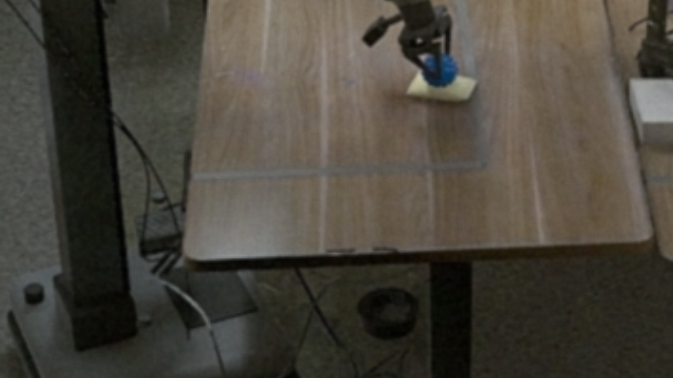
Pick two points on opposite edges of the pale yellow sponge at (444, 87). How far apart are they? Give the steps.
Actual size ≈ 10.6 cm
Edge pixels: (411, 84), (471, 90)
Apparent size = √((471 − 411)² + (90 − 84)²) = 60 px
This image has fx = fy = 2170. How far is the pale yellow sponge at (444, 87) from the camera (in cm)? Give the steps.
Distance from the camera = focal length × actual size / apparent size = 2170 × 10.6 / 60 = 383.4 cm
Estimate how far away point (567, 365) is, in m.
4.485
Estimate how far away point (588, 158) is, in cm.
359.4
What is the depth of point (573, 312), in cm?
463.8
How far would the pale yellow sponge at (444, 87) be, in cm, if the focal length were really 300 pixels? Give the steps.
Distance from the camera = focal length × actual size / apparent size = 300 × 10.6 / 60 = 53.0 cm
